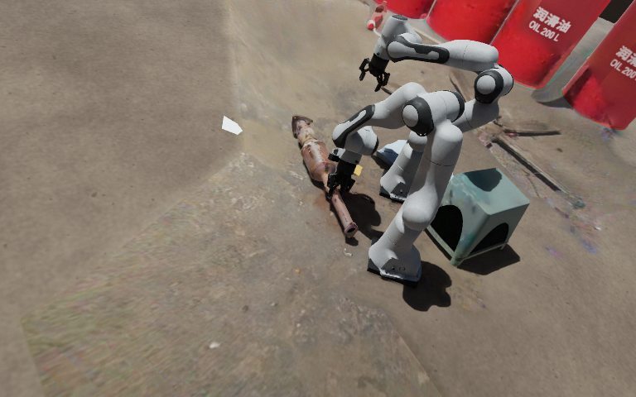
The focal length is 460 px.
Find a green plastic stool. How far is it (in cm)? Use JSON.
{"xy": [475, 202], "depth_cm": 181.5}
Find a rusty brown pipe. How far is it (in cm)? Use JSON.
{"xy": [316, 157], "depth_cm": 198.7}
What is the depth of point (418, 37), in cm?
187.4
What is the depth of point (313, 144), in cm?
203.1
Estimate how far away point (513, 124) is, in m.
3.015
